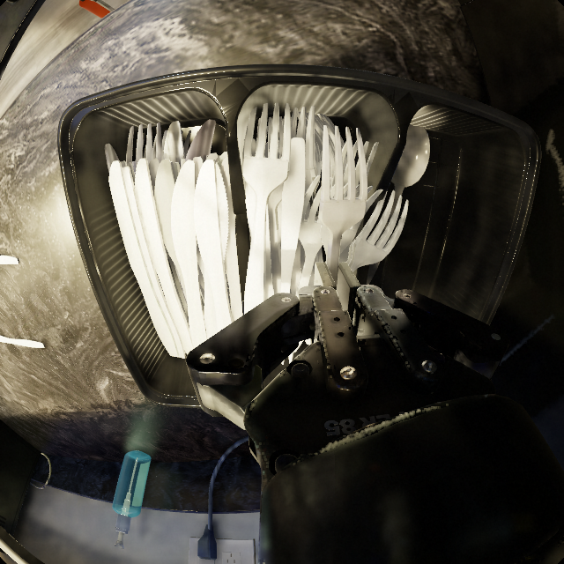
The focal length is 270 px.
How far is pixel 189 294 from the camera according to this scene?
198 millimetres

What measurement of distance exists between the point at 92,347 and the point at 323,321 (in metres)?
0.302

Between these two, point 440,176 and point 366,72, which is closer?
point 366,72

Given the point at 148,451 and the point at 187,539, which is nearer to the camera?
the point at 187,539

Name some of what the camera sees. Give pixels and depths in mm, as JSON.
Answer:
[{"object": "fork", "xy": [341, 217], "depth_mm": 131}, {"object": "plastic utensil", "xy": [290, 238], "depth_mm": 168}]

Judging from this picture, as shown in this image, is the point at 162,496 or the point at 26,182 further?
the point at 162,496

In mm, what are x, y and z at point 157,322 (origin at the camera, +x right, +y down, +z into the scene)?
(-104, 33, 209)

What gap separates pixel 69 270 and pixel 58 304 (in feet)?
0.183

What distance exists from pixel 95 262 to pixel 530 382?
392mm

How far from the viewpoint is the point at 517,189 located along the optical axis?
0.133 m

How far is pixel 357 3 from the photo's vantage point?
11.7 cm

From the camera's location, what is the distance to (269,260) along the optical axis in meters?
0.176

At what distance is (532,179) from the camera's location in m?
0.121

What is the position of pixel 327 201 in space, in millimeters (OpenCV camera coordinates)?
(22, -39, 125)

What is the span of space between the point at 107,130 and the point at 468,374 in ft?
0.708

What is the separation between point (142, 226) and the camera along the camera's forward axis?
0.160 metres

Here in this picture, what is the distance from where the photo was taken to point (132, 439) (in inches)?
15.17

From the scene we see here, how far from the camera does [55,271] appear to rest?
212 mm
